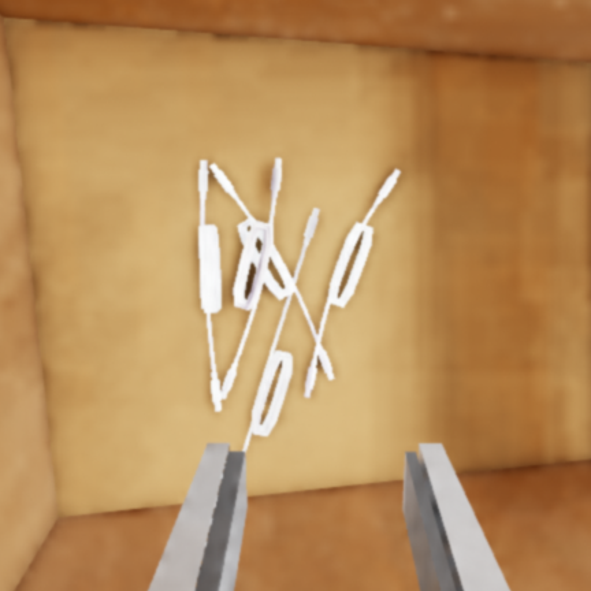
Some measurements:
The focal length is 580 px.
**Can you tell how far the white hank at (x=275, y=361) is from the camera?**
Around 50.1 cm.

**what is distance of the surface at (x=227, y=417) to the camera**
The depth is 52.5 cm.

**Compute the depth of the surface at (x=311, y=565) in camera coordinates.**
Close to 43.9 cm.

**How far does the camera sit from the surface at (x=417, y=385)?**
Somewhere near 53.0 cm.

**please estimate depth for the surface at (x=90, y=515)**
It's roughly 53.0 cm from the lens.

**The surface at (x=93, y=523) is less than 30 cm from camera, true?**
No

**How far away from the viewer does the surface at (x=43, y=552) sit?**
I'd estimate 48.3 cm.

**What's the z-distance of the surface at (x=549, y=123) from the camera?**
About 49.5 cm.

